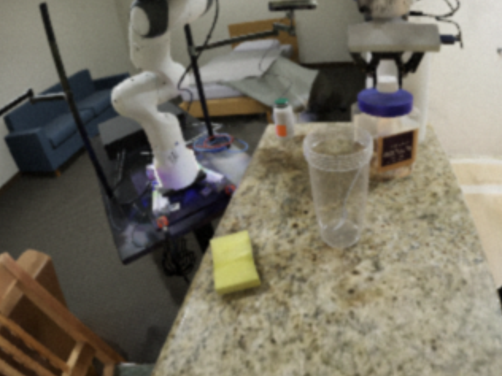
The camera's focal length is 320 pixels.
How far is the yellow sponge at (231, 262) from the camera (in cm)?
53.3
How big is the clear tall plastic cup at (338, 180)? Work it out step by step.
Actual size ≈ 20.1 cm
Endpoints: (338, 123), (338, 247)
Size in pixels = 247 − 123 = 124 px
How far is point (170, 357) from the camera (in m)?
0.382
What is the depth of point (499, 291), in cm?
42.9
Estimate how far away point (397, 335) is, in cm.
37.7
